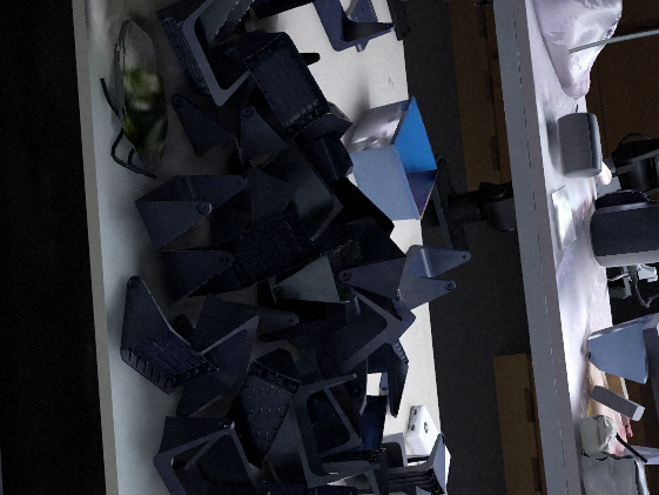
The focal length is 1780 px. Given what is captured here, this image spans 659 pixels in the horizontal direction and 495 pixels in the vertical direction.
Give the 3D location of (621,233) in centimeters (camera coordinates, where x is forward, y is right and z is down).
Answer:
(261.6, 43.0, -2.1)

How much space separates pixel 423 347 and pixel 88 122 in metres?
1.196

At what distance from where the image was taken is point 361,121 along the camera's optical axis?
310.0 centimetres

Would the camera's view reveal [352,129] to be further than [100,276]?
Yes

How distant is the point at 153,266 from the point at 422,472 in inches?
27.91

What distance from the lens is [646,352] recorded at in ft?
8.176

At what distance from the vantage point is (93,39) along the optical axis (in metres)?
2.234

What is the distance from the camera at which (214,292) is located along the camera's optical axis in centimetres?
234.6

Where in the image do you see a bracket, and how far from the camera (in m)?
(267, 378), 2.356 m

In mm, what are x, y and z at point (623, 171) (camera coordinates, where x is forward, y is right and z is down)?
(3371, 557, -145)

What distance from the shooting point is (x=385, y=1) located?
3333mm

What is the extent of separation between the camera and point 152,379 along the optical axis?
2.246 m

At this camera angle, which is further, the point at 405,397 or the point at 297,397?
the point at 405,397

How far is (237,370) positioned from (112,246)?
0.249m

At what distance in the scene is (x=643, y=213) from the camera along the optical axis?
2.614m

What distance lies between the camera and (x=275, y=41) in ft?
8.117

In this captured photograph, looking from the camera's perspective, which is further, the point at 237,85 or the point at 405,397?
the point at 405,397

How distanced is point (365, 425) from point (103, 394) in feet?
2.457
